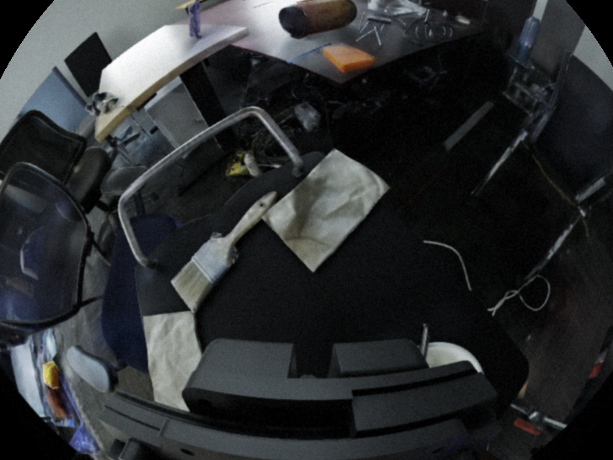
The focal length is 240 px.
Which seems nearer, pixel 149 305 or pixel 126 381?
pixel 149 305

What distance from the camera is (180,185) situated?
50.46 inches

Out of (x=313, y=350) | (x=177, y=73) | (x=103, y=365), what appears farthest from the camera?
(x=177, y=73)

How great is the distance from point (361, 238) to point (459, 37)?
1.35 metres

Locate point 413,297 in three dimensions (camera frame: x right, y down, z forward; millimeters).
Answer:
(133, 84, 266)

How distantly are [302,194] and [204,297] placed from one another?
20.0 cm

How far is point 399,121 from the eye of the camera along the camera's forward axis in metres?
1.25

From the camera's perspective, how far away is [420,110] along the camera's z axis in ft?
4.16

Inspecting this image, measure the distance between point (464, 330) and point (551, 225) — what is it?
4.632ft

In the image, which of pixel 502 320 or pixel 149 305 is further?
pixel 502 320

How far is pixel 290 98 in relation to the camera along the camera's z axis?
150.6 cm

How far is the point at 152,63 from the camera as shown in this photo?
65.8cm

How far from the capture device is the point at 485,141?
45.41 inches

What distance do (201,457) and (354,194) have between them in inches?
12.63

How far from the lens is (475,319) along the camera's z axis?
0.24m

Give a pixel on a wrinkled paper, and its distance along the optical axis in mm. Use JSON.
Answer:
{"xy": [338, 185], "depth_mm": 332}

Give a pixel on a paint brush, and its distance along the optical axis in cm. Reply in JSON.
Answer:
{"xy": [208, 270], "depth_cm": 30.4}

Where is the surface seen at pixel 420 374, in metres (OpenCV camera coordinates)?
(0.022, 0.027, 0.036)

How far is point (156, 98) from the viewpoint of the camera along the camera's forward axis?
1.04 metres
